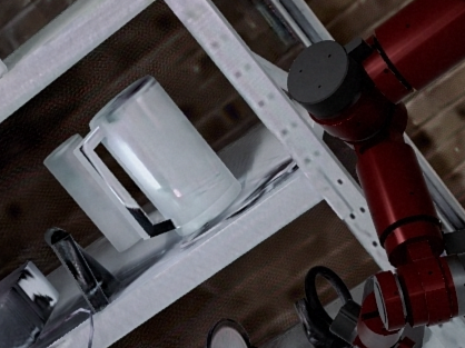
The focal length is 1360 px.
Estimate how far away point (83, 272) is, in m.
2.381
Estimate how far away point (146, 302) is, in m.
2.358
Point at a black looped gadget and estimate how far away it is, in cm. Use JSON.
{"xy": [318, 337], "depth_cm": 264.3}
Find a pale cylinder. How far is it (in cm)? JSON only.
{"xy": [138, 146], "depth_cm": 235.1}
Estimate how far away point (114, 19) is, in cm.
216.8
